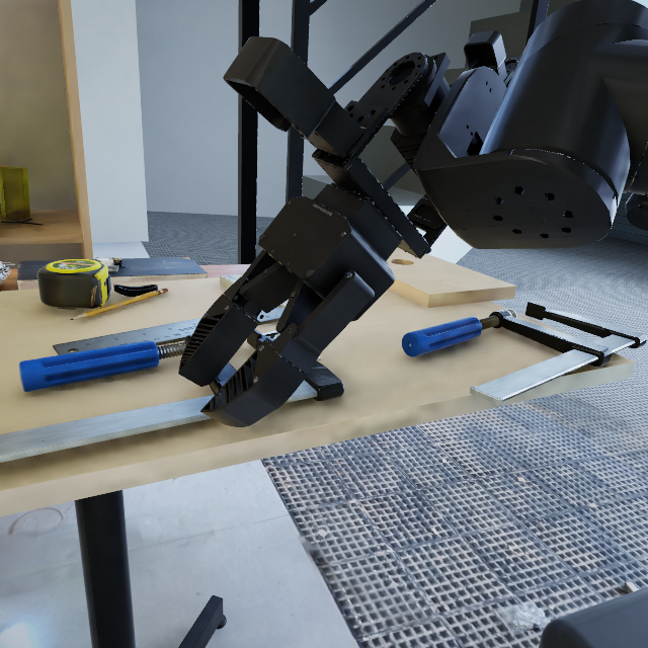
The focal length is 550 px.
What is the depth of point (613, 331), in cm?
57.6
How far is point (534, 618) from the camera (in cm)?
123.4
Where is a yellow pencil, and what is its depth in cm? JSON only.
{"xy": [94, 313], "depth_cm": 56.2}
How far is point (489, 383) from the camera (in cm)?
42.4
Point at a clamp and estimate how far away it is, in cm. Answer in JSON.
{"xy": [623, 336], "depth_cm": 56.8}
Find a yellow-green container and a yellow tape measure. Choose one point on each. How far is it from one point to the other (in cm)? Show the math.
Yellow-green container: at (14, 206), depth ~ 154.3 cm
Yellow tape measure: at (57, 278), depth ~ 56.2 cm
Difference across the image ~ 66.3 cm
Depth difference = 154.3 - 56.2 = 98.1 cm
Total distance = sqrt(difference across the image**2 + depth difference**2) = sqrt(66.3**2 + 98.1**2) = 118.4 cm
